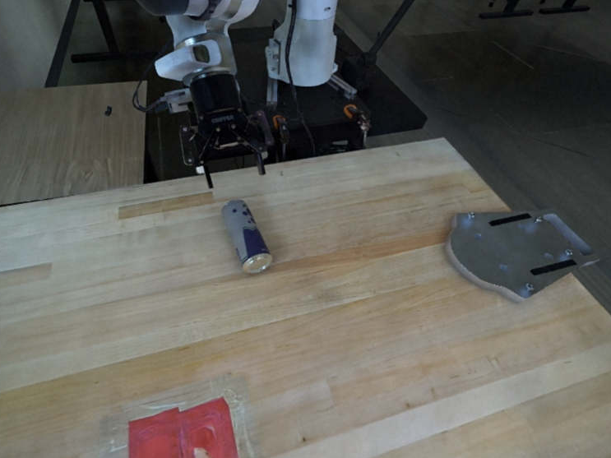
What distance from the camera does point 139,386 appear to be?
0.411 meters

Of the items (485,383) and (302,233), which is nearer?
(485,383)

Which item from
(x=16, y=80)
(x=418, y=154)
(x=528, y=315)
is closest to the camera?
(x=528, y=315)

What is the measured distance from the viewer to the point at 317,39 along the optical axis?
28.15 inches

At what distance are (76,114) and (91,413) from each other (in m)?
0.734

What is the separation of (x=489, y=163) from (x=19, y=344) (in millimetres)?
2286

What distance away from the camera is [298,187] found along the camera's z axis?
0.681 m

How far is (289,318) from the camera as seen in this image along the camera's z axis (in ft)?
1.647

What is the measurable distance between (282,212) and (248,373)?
12.16 inches

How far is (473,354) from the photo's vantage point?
51.2cm

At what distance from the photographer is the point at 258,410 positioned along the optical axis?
1.372 ft

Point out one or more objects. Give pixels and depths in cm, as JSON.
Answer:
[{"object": "can", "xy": [253, 260], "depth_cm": 50.2}]

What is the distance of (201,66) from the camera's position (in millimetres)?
425

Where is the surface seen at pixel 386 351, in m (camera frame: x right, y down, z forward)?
(0.118, 0.187, 0.494)

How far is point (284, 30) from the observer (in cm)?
73.5

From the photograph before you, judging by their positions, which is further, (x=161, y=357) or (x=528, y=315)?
(x=528, y=315)

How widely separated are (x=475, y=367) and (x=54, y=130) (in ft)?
3.311

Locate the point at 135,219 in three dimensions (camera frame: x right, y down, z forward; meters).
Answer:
(-0.334, -0.017, 0.574)
